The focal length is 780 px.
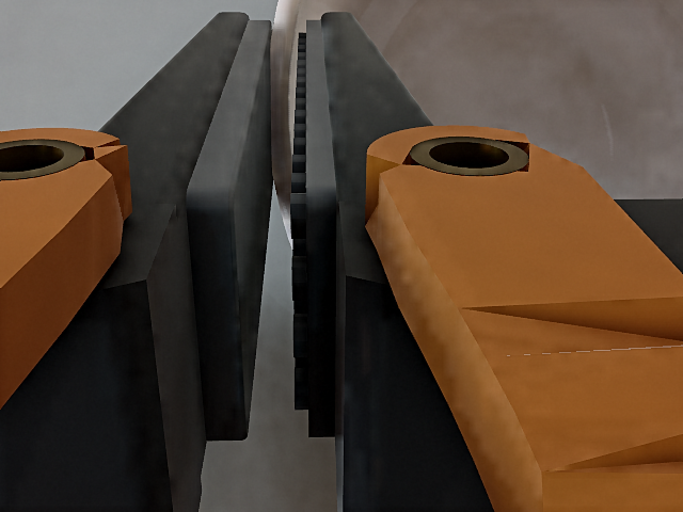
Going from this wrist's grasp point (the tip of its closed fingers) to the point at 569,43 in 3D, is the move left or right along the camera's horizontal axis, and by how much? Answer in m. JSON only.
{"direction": "right", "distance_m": 0.056}

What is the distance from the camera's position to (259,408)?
0.562 feet

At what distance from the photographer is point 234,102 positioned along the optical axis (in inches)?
2.68

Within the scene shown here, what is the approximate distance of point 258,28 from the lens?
0.325 ft

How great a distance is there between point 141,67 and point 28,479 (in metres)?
0.134

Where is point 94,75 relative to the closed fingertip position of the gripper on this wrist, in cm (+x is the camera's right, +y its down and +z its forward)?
(-4.3, -1.5, 5.3)

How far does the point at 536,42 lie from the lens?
0.547 ft

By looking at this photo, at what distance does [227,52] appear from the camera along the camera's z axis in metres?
0.083

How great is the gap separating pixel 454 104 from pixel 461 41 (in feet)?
0.043

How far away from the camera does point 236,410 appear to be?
5.7cm

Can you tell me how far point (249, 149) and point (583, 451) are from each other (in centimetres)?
4.7

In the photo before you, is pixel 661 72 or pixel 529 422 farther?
pixel 661 72

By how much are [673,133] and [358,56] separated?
4.46 inches

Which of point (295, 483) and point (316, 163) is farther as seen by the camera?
point (295, 483)

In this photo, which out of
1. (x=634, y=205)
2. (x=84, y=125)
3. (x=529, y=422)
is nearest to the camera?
(x=529, y=422)

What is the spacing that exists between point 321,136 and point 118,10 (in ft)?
0.388

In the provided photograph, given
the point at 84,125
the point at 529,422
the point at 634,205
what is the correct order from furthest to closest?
the point at 84,125, the point at 634,205, the point at 529,422

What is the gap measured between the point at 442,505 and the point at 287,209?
6.2cm

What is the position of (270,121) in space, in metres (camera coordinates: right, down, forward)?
(-0.009, -0.017, 0.099)

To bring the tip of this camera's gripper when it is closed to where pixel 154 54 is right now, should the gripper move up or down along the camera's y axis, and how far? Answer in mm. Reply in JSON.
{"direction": "up", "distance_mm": 20}

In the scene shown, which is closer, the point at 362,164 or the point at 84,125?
the point at 362,164

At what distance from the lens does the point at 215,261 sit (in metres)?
0.051

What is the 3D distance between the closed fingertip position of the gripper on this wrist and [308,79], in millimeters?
33

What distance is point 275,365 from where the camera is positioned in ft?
0.562

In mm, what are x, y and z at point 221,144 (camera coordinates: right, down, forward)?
(-9, -8, 58)

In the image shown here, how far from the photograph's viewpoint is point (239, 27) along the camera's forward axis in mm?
96

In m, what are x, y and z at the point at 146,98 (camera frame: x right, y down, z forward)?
(-0.016, -0.013, 0.066)
